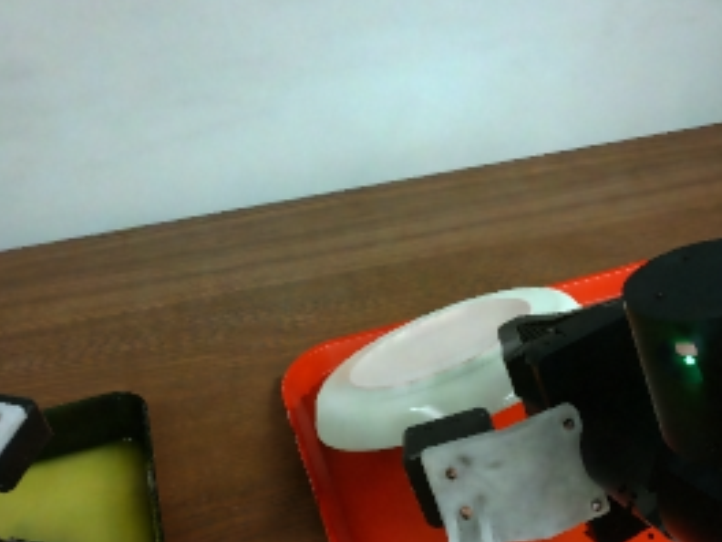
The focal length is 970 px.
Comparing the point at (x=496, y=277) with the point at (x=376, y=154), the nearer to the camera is the point at (x=496, y=277).
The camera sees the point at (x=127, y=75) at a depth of 842 mm.
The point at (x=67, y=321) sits 792 mm from the camera.
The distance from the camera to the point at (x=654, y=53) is 915 mm.
